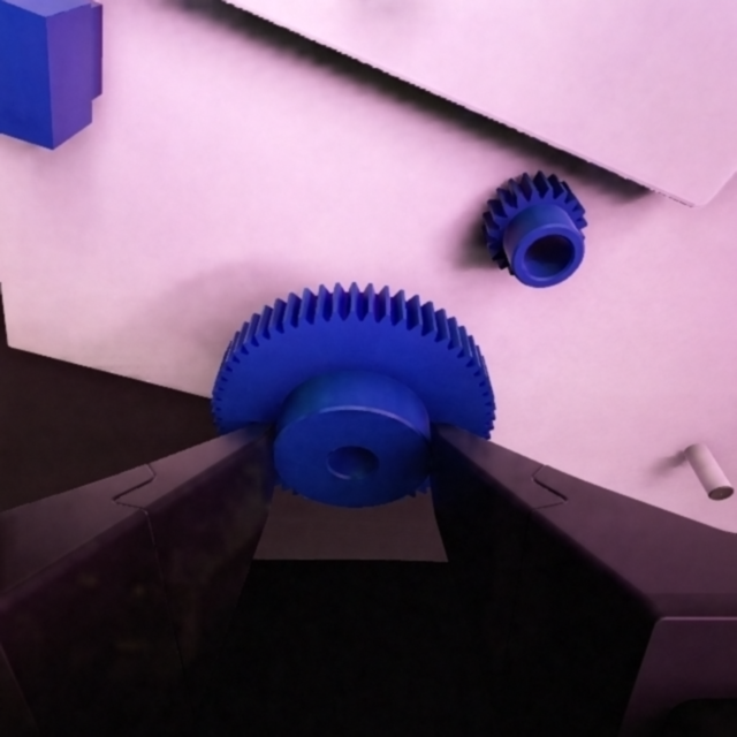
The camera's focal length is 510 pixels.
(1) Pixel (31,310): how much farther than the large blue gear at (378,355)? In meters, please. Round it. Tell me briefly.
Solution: Relative to the large blue gear at (378,355), pixel (31,310) is further back by 0.05 m.
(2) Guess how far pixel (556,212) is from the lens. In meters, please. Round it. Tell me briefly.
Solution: Pixel (556,212) sits 0.11 m from the camera.
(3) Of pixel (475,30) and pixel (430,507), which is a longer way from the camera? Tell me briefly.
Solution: Between pixel (475,30) and pixel (430,507), the one lying at greater depth is pixel (430,507).
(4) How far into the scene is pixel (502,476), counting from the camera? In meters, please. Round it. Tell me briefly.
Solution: The distance between the lens and pixel (502,476) is 0.07 m.
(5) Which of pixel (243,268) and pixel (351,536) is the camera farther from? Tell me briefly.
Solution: Comparing how far pixel (243,268) and pixel (351,536) are from the camera, the farther is pixel (351,536).
